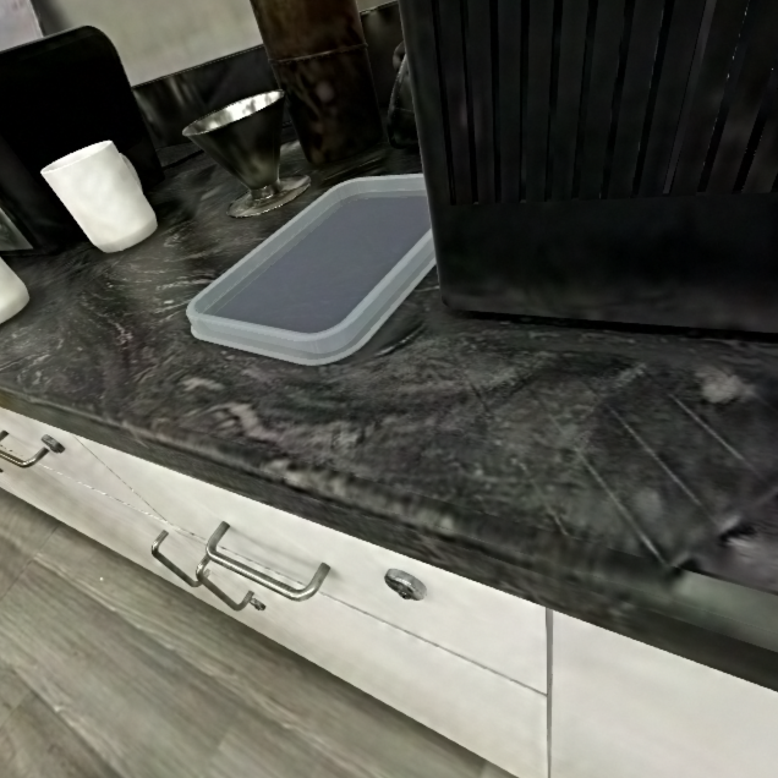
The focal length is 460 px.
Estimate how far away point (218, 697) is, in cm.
101.9
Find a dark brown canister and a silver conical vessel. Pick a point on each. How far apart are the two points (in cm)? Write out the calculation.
Dark brown canister: at (312, 42), depth ≈ 44.1 cm
Silver conical vessel: at (252, 140), depth ≈ 42.9 cm
Offset across the image ≈ 11.5 cm
Depth offset = 44.1 − 42.9 = 1.2 cm
Total distance = √(offset across the image² + depth offset²) = √(11.5² + 1.2²) = 11.6 cm
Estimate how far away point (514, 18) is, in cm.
14.8
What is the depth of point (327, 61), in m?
0.452
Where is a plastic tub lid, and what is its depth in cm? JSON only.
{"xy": [365, 242], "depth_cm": 35.2}
